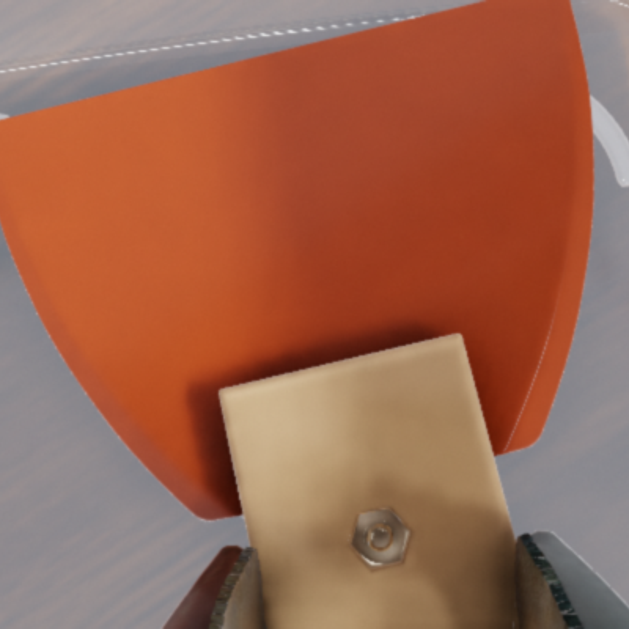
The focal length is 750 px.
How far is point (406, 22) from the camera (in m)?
0.121
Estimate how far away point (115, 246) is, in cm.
11.6
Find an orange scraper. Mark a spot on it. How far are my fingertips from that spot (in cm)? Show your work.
Where the fingertips would meet: pixel (387, 576), depth: about 9.8 cm
Orange scraper: pixel (360, 411), depth: about 10.0 cm
Ahead = object depth - fingertip depth = 10.0 - 9.8 = 0.2 cm
Right of the fingertips: about -0.3 cm
Down from the fingertips: about -2.1 cm
Distance = sqrt(ahead^2 + right^2 + down^2) = sqrt(0.2^2 + (-0.3)^2 + (-2.1)^2) = 2.1 cm
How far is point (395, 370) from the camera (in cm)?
10.1
